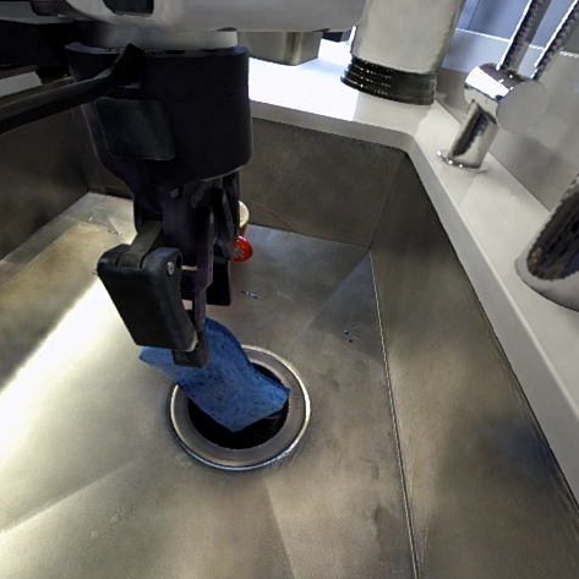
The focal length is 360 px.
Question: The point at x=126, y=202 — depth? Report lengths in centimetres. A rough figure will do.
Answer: about 52 centimetres

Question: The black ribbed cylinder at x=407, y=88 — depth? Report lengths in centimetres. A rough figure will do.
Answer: about 56 centimetres

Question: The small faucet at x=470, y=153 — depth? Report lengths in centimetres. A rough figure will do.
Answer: about 35 centimetres

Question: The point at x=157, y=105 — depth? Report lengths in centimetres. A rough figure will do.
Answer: about 13 centimetres

